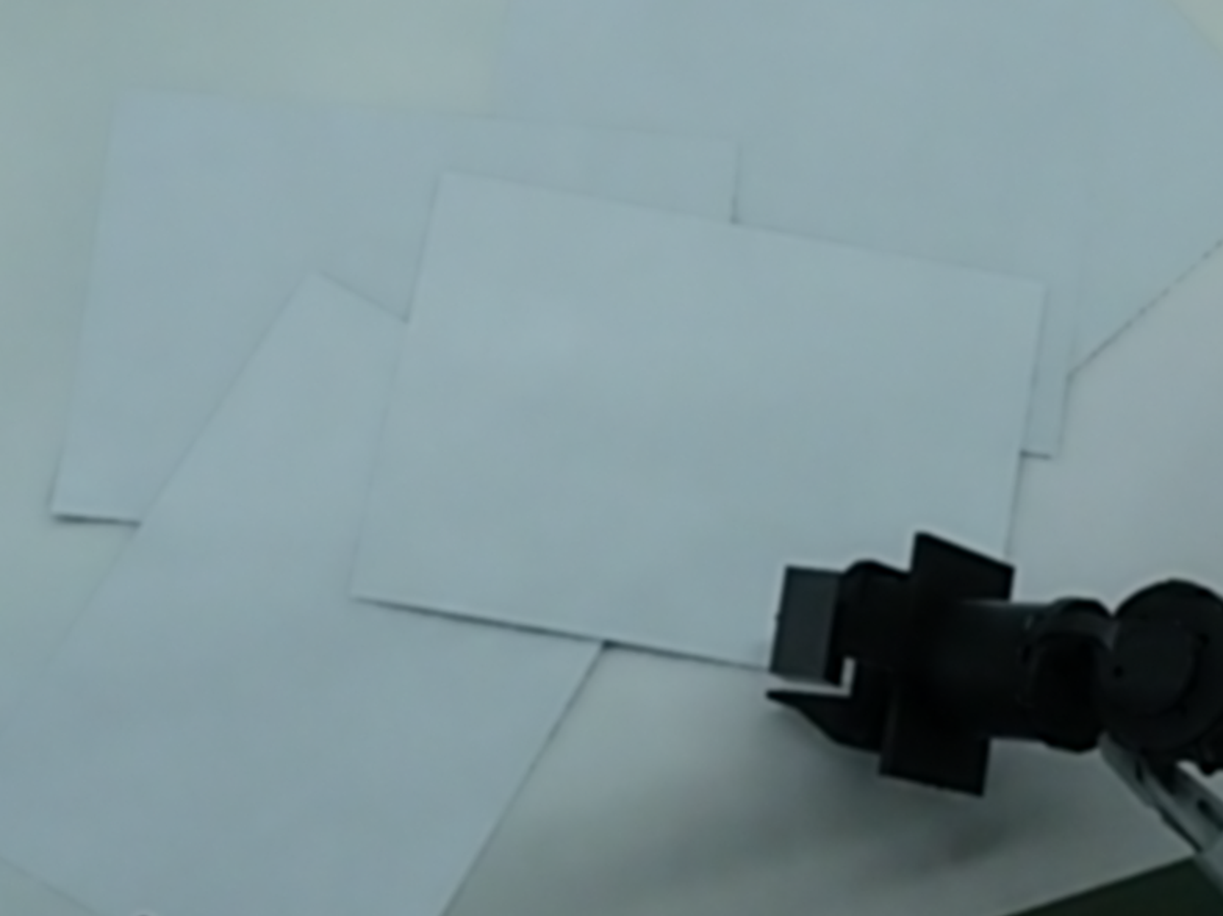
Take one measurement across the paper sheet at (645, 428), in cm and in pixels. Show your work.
Actual span ≈ 29.6 cm
Opposite edges: (395, 382), (1011, 497)
Span in pixels = √((1011 − 395)² + (497 − 382)²) = 627 px
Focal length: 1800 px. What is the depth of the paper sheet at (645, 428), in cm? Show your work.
Distance from the camera = focal length × actual span / span in pixels = 1800 × 29.6 / 627 = 85.0 cm
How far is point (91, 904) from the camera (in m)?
0.797
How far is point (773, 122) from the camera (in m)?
0.889
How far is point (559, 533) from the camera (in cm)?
83.9
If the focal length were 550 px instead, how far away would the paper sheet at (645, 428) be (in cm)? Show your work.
Distance from the camera = focal length × actual span / span in pixels = 550 × 29.6 / 627 = 26.0 cm
